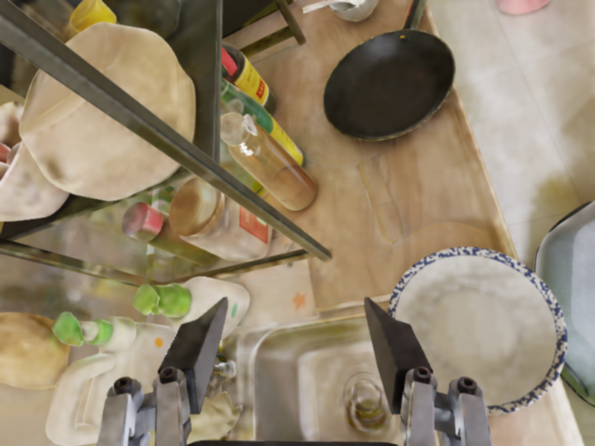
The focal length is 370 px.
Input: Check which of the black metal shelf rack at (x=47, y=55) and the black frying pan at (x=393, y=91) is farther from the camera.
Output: the black frying pan
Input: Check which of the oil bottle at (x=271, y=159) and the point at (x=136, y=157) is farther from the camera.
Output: the oil bottle at (x=271, y=159)
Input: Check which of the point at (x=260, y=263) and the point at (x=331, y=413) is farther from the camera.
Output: the point at (x=331, y=413)
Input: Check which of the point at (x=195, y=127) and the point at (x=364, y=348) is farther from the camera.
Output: the point at (x=364, y=348)
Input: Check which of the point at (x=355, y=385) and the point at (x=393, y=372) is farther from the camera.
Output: the point at (x=355, y=385)
